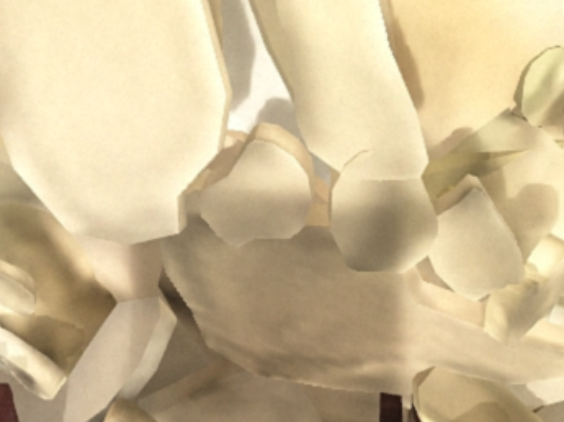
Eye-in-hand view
Seen from the camera, which is farther off, the surface at (170, 112) or the surface at (147, 403)?
=> surface at (147, 403)
The surface at (483, 396) closer than 50mm to the lens? True or false?
=> False
What's the spatial distance between the surface at (218, 103) and the surface at (252, 110) (mm)? Leave out the unit.
=> 16
Find the distance between the surface at (252, 110) and the camera. Measure in mm. Leave out the unit.
=> 89
